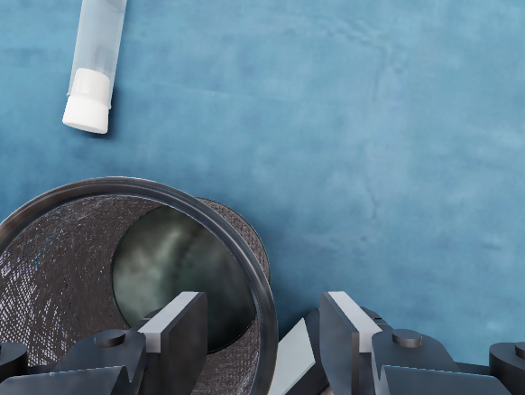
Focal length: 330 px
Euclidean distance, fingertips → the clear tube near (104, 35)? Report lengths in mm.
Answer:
154 mm.
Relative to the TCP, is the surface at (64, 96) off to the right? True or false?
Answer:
False.
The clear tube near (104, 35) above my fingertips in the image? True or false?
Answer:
True.
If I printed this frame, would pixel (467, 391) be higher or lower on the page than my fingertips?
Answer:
Lower.
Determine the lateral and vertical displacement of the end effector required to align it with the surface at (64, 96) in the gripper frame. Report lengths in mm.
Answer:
107 mm to the left; 95 mm up.
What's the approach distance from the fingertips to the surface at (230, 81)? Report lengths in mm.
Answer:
79 mm.
